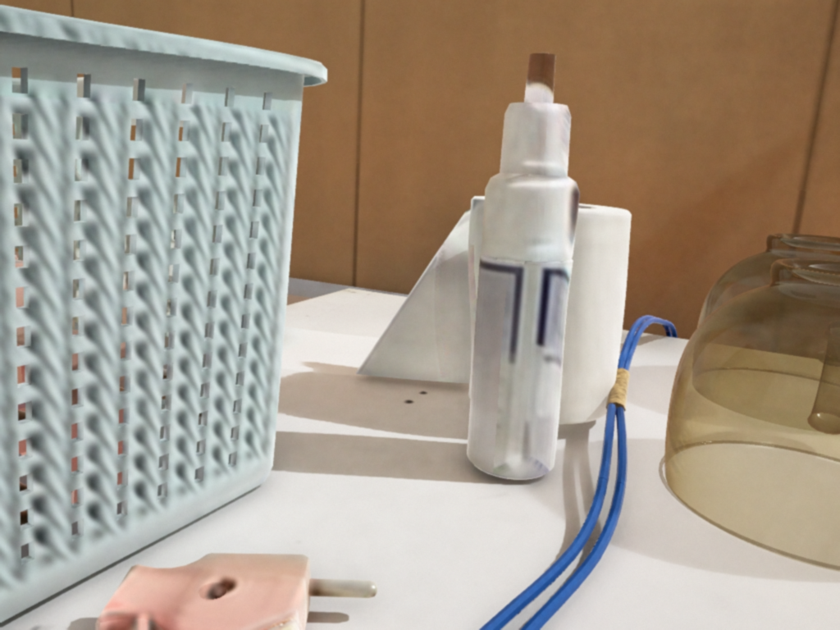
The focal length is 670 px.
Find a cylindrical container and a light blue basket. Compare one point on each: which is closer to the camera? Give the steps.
Cylindrical container: at (519, 402), depth ≈ 23.7 cm
Light blue basket: at (89, 276), depth ≈ 15.8 cm
Comparison: 15.8 < 23.7
Closer: light blue basket
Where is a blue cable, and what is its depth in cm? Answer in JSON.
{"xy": [618, 400], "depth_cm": 28.1}
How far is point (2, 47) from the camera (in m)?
0.13
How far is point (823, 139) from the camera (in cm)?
82.4
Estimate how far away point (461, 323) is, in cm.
34.2
